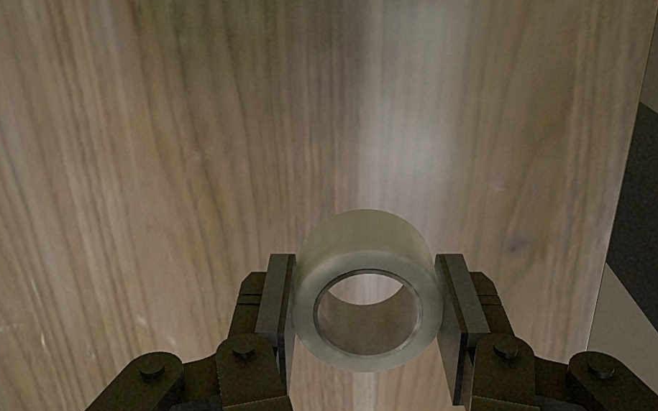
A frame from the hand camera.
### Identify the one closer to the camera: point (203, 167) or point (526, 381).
Point (526, 381).

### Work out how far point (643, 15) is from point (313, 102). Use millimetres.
Roughly 134 mm.

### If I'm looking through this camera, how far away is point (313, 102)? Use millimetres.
Roughly 263 mm.

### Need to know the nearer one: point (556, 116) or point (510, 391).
Point (510, 391).

